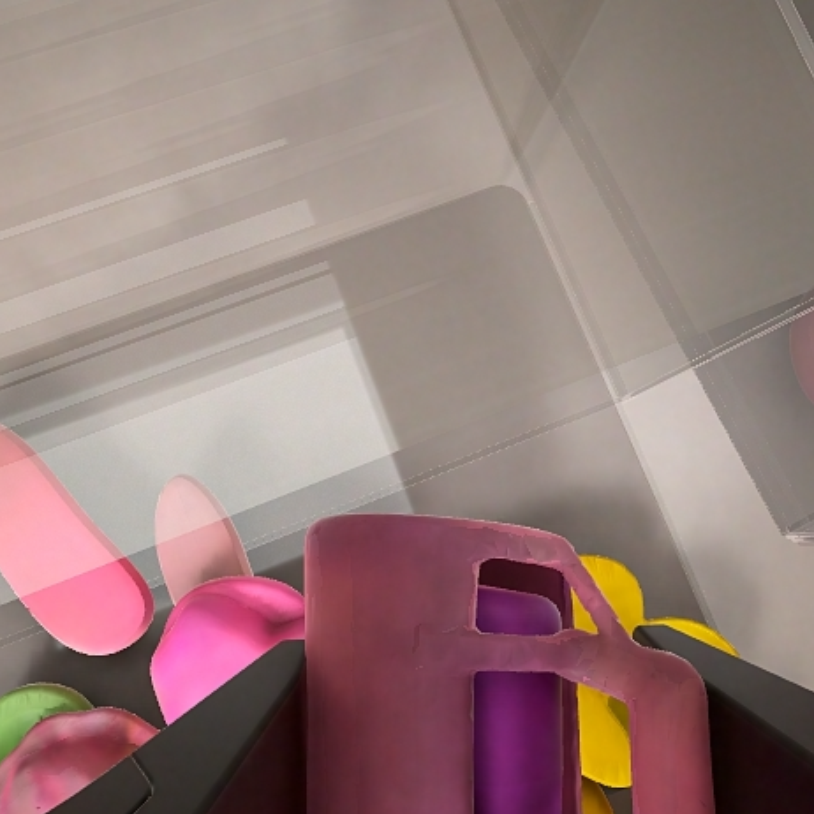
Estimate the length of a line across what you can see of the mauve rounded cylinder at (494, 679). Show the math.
True size ≈ 4.3 cm
Edges: (307, 679), (702, 679)
Size in pixels = 702 - 307 = 395 px
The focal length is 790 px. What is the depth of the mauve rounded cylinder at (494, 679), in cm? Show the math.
Depth = focal length · true size / size in pixels = 790 · 4.3 / 395 = 8.6 cm
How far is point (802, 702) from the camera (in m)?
0.077
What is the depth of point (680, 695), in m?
0.080
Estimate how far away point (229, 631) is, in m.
0.167
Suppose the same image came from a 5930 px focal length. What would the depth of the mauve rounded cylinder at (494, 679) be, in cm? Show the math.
Depth = focal length · true size / size in pixels = 5930 · 4.3 / 395 = 64.6 cm
